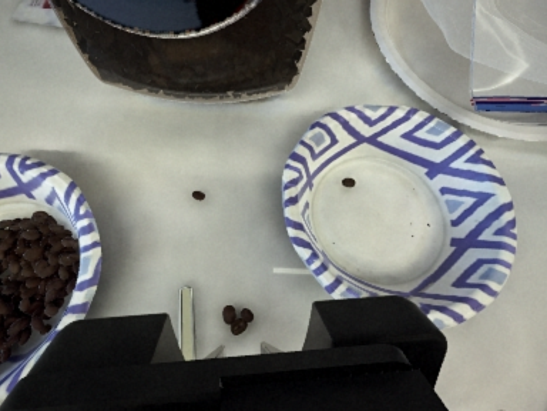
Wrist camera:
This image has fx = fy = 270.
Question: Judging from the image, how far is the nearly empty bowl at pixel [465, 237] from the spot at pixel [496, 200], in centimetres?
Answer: 3.0 centimetres

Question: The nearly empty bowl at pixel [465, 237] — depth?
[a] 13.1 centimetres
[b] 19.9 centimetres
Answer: [b]

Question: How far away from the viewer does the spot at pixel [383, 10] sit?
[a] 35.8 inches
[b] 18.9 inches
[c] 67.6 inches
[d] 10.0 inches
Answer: [d]

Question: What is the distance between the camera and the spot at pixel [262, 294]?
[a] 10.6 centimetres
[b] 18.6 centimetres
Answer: [b]

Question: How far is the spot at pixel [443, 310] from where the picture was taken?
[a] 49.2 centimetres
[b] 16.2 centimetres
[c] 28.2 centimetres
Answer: [b]

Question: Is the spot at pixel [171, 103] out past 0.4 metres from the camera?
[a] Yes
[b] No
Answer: [b]

